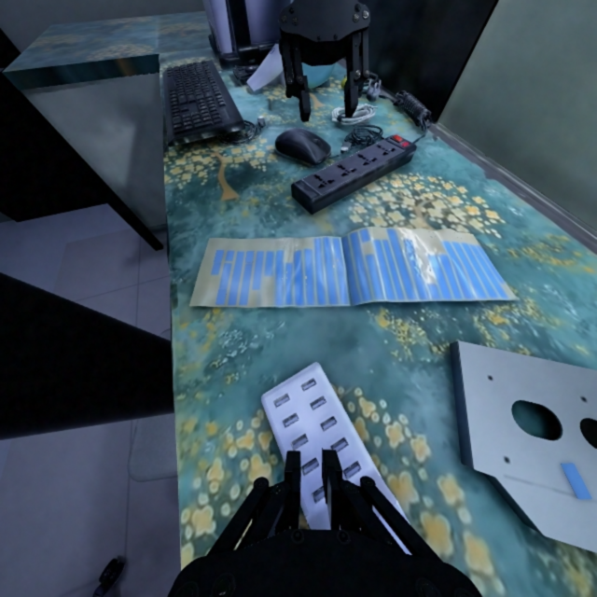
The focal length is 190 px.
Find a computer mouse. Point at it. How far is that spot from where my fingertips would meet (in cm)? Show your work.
Where the fingertips would meet: at (310, 457), depth ≈ 12.3 cm
Computer mouse: at (309, 149), depth ≈ 32.8 cm
Forward = object depth − fingertip depth = 32.8 − 12.3 = 20.5 cm
Right of the fingertips ≈ 1.1 cm
Down from the fingertips ≈ -36.1 cm
Total distance = √(forward² + right² + down²) = √(20.5² + 1.1² + (-36.1)²) = 41.5 cm
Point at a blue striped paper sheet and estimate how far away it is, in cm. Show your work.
Location: (271, 279)
Edges: (198, 272), (490, 261)
Size in the image = √((490 − 198)² + (272 − 261)²) = 292 px
Physical size ≈ 36.4 cm
Depth = focal length × physical size ÷ size in the image = 190 × 36.4 ÷ 292 = 23.7 cm
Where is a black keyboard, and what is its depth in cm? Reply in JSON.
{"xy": [189, 118], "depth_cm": 37.4}
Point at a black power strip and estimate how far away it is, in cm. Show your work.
Location: (378, 162)
Edges: (347, 156), (362, 188)
Size in the image = √((362 − 347)² + (188 − 156)²) = 35 px
Physical size ≈ 5.7 cm
Depth = focal length × physical size ÷ size in the image = 190 × 5.7 ÷ 35 = 30.9 cm
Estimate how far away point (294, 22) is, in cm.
18.0
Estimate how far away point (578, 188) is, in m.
0.266
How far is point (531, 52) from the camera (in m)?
0.270
